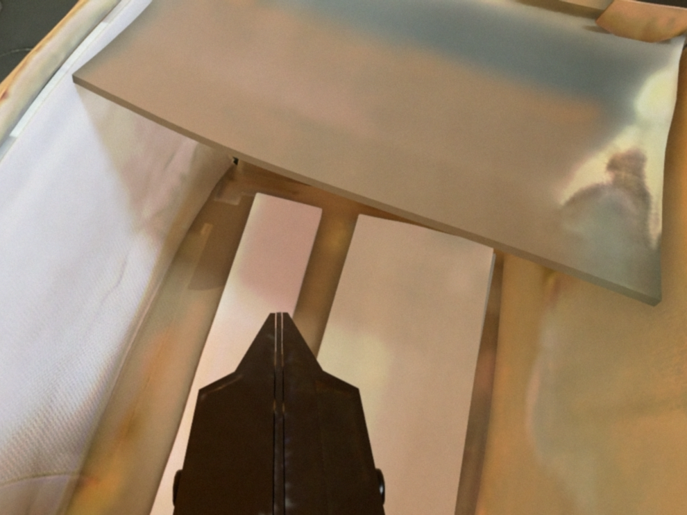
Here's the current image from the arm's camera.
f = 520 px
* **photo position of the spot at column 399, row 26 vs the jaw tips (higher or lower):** higher
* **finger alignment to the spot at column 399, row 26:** 5.4 cm right / 5.2 cm up
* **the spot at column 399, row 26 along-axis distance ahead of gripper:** 16.1 cm
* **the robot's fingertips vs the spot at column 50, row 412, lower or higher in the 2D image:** higher
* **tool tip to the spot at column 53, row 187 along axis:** 11.8 cm
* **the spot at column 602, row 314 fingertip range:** 18.5 cm
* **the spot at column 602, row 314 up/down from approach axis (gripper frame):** 6.1 cm down
